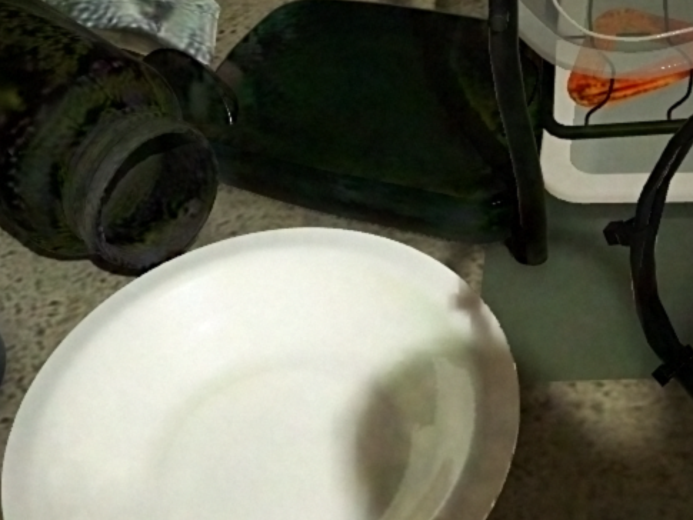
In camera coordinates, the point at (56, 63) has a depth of 0.676 m.
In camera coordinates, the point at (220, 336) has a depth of 0.664 m.
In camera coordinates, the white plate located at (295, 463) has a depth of 0.616 m.
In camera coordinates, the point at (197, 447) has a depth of 0.634 m.
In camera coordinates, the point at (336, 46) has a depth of 0.784 m.
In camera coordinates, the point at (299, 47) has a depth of 0.788 m.
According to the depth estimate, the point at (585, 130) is 0.615 m from the camera.
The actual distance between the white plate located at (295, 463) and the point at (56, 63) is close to 0.231 m.
